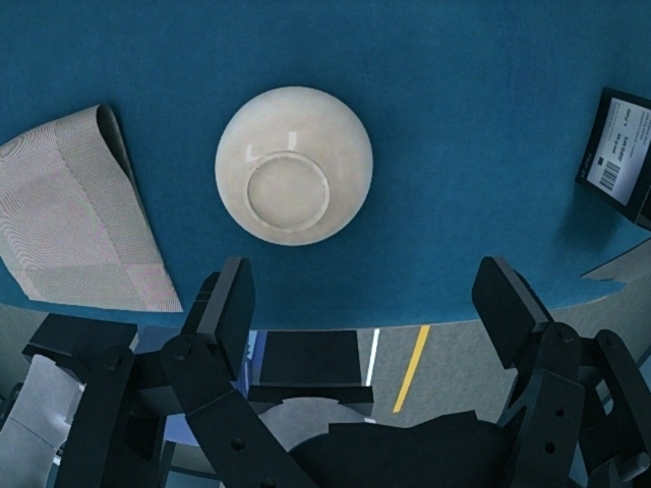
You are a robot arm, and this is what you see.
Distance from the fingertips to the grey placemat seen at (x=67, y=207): 298 mm.
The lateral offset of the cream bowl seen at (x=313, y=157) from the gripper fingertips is 23 mm to the left.
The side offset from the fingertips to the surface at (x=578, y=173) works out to 226 mm to the right.
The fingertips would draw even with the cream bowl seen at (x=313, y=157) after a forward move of 76 mm.
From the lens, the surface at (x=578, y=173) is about 220 mm away.
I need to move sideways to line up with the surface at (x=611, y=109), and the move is 236 mm to the right.
